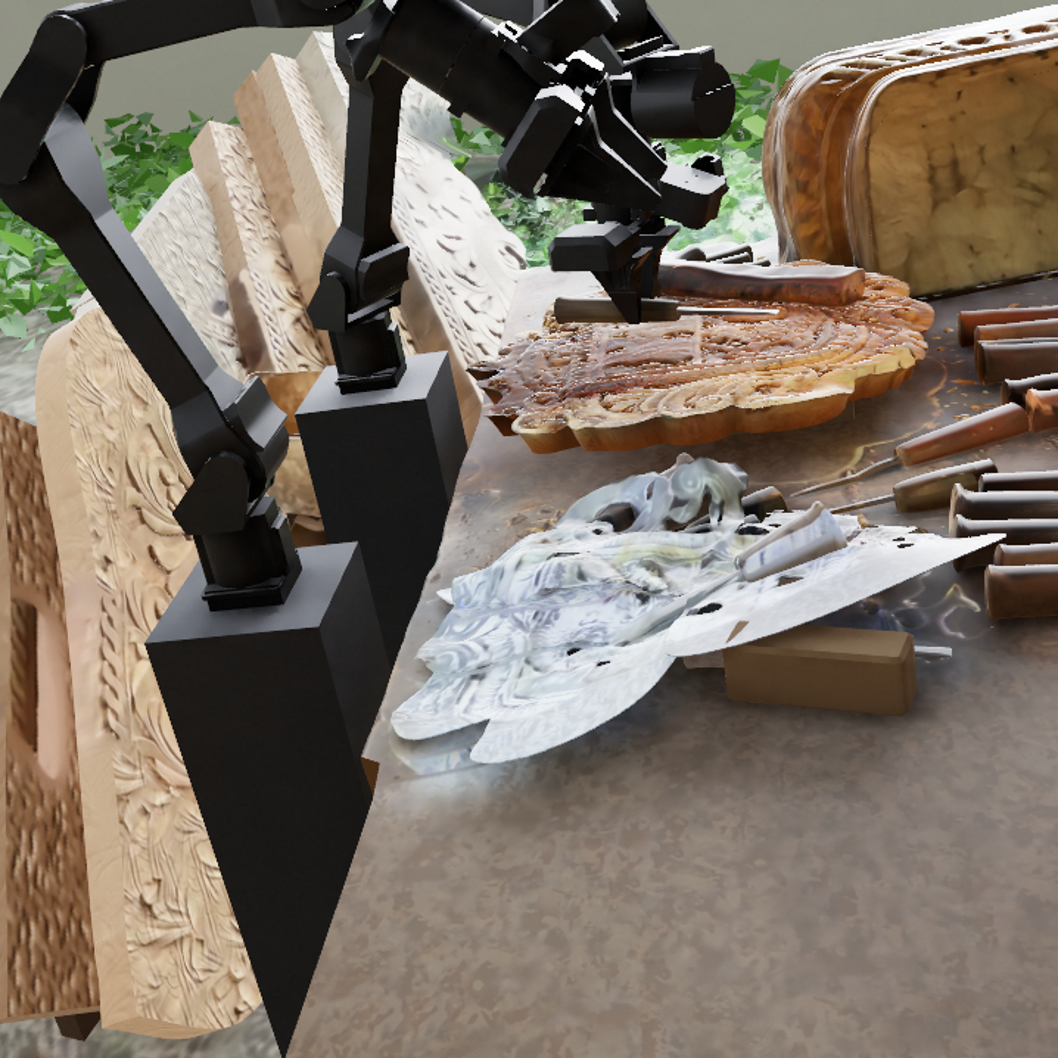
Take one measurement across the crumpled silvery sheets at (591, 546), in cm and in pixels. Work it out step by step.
Real span ≈ 21.6 cm
Edges: (452, 585), (742, 505)
Apparent span = √((742 − 452)² + (585 − 505)²) = 301 px
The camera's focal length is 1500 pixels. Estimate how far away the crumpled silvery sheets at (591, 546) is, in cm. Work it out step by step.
Depth = focal length × real span / apparent span = 1500 × 21.6 / 301 = 107.6 cm
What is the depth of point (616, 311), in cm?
130.5
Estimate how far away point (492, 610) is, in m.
1.058
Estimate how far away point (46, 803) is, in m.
1.991
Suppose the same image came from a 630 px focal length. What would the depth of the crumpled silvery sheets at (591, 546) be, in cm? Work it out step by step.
Depth = focal length × real span / apparent span = 630 × 21.6 / 301 = 45.2 cm
